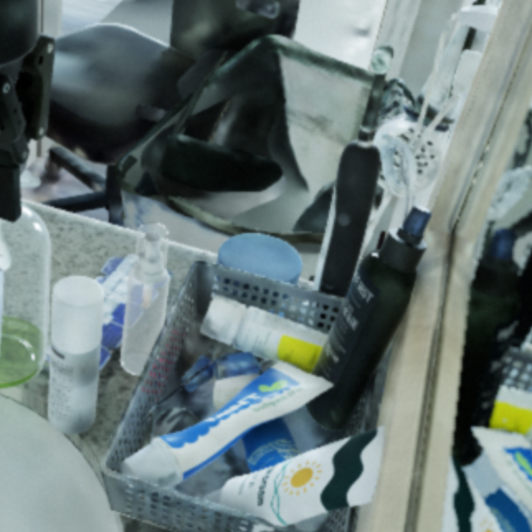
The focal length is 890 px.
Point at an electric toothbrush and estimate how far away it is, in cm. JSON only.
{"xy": [361, 174], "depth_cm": 63.4}
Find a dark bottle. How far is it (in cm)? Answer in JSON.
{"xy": [347, 344], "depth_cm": 61.3}
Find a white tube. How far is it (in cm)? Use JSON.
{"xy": [296, 496], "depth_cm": 50.2}
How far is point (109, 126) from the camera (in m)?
1.821
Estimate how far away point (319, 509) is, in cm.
48.5
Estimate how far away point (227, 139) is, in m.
1.480
